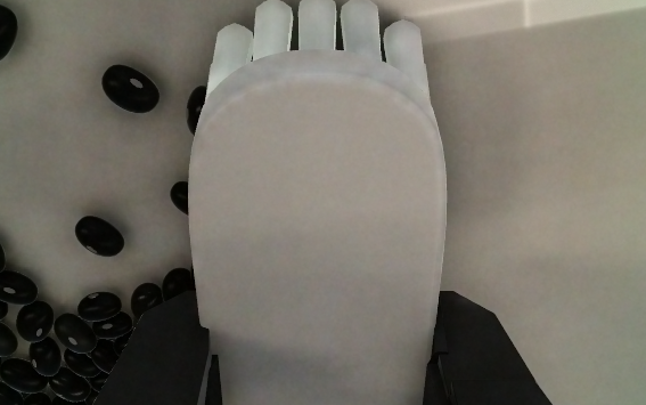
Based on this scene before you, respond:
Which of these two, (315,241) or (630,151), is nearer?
(315,241)

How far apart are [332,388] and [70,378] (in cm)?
6.2

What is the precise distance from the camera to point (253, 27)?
12.2cm

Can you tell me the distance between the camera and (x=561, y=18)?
122 mm

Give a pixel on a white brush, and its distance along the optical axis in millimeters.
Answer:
(333, 321), 120 millimeters

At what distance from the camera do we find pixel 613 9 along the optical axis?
0.396 ft

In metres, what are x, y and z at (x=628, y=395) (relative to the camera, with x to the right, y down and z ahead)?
(0.064, 0.040, 0.170)

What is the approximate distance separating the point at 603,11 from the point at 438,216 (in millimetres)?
42

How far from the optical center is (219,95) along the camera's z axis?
10.2 cm

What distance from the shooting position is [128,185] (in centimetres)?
13.9

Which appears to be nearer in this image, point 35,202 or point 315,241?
point 315,241

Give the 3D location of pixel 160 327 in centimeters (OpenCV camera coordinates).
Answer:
(-2.4, 1.9, 12.1)

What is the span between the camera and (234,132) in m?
0.101

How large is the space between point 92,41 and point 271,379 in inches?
2.33

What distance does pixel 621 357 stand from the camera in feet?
0.536

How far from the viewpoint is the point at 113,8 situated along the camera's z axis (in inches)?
4.73

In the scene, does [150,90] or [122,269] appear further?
[122,269]
